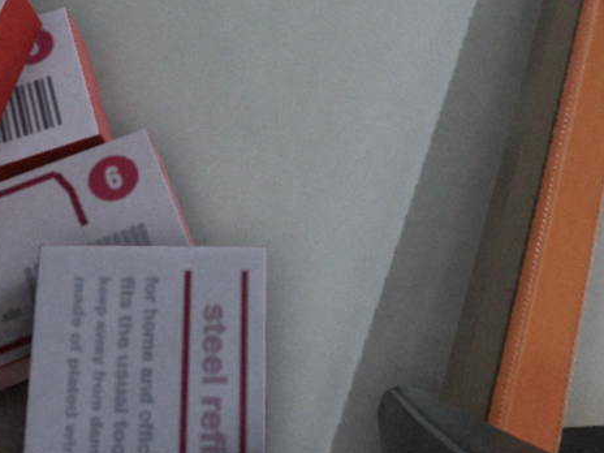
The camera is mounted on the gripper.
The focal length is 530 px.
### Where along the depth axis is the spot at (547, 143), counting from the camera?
Roughly 10.6 centimeters from the viewpoint.

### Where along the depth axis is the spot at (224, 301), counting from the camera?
Roughly 8.3 centimeters from the viewpoint.

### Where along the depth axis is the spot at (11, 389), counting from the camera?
Roughly 10.1 centimeters from the viewpoint.

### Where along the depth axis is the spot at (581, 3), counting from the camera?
Roughly 12.0 centimeters from the viewpoint.

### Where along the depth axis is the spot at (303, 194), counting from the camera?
Roughly 11.8 centimeters from the viewpoint.

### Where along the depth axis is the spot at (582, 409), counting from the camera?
Roughly 104.5 centimeters from the viewpoint.

